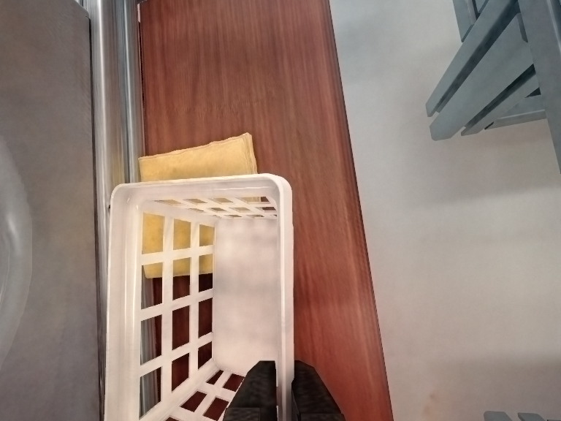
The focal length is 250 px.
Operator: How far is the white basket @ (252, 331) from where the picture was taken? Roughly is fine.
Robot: 17 cm
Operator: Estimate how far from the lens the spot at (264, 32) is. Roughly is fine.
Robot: 20 cm
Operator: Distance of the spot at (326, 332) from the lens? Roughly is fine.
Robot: 17 cm
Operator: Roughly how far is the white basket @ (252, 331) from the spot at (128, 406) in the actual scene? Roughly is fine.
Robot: 8 cm
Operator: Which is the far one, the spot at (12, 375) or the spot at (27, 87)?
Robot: The spot at (27, 87)
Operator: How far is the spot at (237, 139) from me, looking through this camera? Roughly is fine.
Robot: 19 cm
